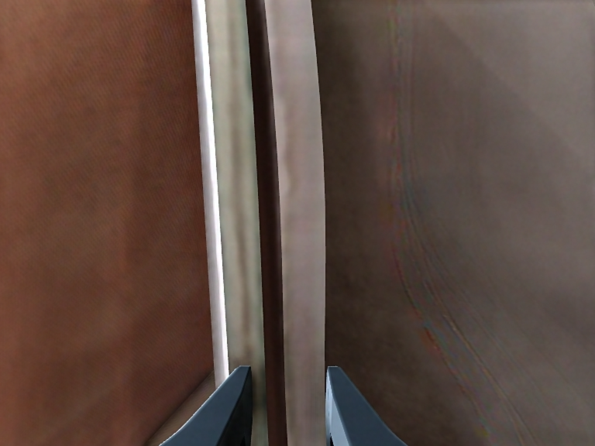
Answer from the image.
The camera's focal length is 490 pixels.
gripper to the curved plywood panel seen at (217, 57): go left or go right?
left
How far forward until the jaws are level with the curved plywood panel seen at (217, 57)?
1.5 cm
Is the robot's tool lined up with point (63, 279), allowing 5 cm of error? Yes or no?
no
Is the fingertip distance to point (71, 327) shorter than 10 cm? Yes or no?
no
On which side, left or right, of the fingers is point (425, 238)?
right
